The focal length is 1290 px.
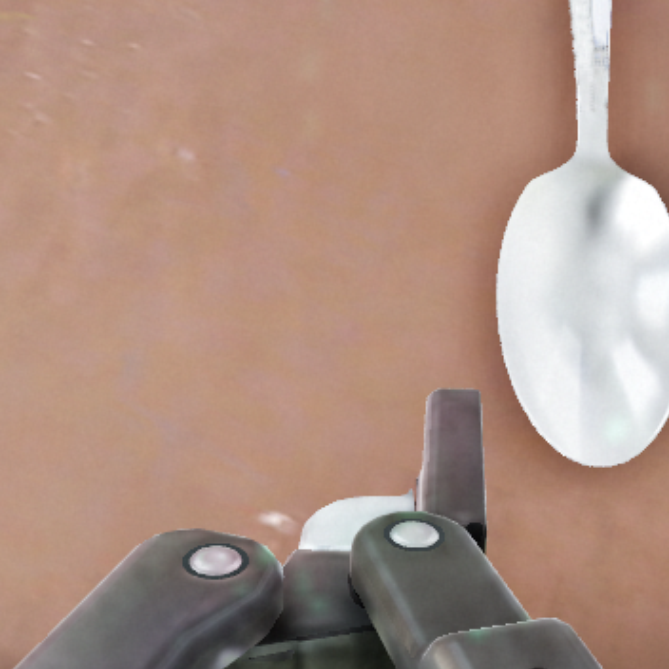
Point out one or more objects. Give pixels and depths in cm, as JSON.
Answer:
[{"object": "spoon", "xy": [584, 303], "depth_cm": 22.7}]

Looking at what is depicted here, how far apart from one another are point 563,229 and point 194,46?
0.261 feet

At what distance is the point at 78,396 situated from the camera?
0.227 m

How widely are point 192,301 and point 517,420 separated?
0.201ft

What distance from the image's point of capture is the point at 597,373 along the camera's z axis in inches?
8.64

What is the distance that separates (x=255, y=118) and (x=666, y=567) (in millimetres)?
111

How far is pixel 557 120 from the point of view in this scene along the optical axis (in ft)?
0.796

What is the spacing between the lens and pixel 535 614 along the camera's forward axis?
0.209m

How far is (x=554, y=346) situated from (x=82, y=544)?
0.086 meters

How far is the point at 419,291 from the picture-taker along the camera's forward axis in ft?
0.758

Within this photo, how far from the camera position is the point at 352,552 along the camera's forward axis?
0.120 m

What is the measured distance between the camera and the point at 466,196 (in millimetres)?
238

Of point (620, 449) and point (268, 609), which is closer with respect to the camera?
point (268, 609)

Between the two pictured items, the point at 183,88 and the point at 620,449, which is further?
the point at 183,88

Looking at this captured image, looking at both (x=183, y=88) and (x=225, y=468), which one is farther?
(x=183, y=88)

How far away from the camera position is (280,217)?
0.779 ft

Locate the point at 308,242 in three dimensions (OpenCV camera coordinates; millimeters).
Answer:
(-5, -17, 235)

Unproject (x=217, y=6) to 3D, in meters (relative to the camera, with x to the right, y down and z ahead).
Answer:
(-0.022, -0.064, 0.255)
